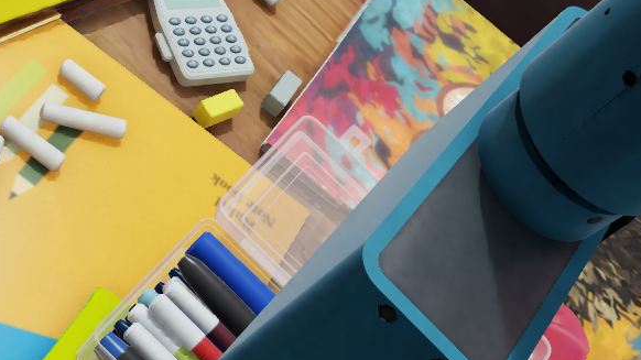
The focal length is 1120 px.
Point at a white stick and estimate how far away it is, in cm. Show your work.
Location: (51, 115)
Edges: (39, 110), (125, 130)
Size in the image = sqrt((125 - 39)**2 + (130 - 110)**2) = 88 px
True size ~ 3.9 cm
Distance from the camera = focal length * true size / size in the image = 1120 * 3.9 / 88 = 49.6 cm
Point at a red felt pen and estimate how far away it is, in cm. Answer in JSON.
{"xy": [185, 330], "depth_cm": 42.9}
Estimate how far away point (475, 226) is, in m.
0.275
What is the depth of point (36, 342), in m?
0.441
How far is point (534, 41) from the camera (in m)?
0.333
